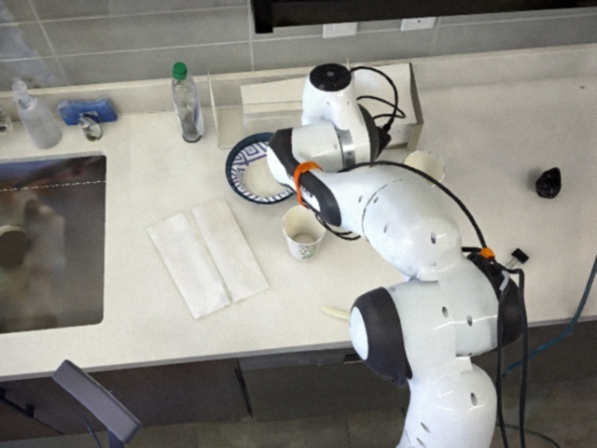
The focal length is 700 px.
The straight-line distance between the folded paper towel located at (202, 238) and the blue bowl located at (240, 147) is 0.2 meters.
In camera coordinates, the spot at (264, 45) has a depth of 1.5 meters.
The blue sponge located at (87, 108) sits 1.6 meters from the camera.
